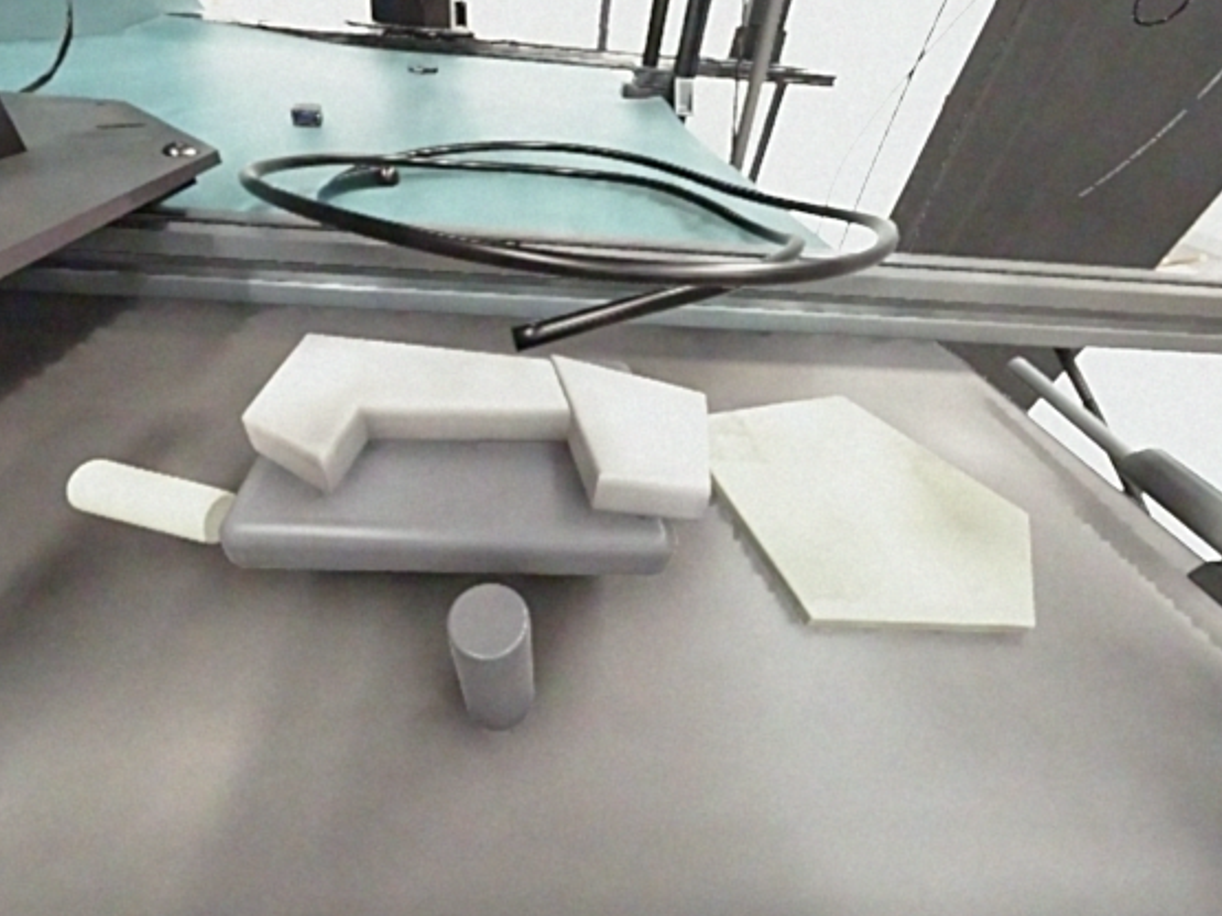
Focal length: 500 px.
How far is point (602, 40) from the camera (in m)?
0.93
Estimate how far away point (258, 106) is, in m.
0.37
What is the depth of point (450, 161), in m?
0.26
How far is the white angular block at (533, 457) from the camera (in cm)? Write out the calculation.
Real size: about 6.0 cm
Endpoints: (258, 450), (708, 462)
Size in the image = sqrt((708 - 258)^2 + (462 - 450)^2) = 450 px
Distance from the camera = focal length * real size / size in the image = 500 * 6.0 / 450 = 6.7 cm
